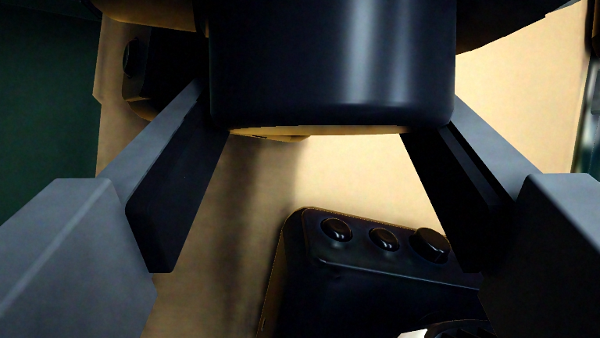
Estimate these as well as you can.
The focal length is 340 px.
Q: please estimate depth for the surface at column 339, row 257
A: ~204 mm
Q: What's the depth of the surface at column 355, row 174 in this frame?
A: ~264 mm
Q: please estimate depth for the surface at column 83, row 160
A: ~902 mm
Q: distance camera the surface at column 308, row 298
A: ~195 mm
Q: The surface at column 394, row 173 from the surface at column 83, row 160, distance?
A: ~904 mm
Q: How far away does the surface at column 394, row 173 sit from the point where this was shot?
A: ~271 mm
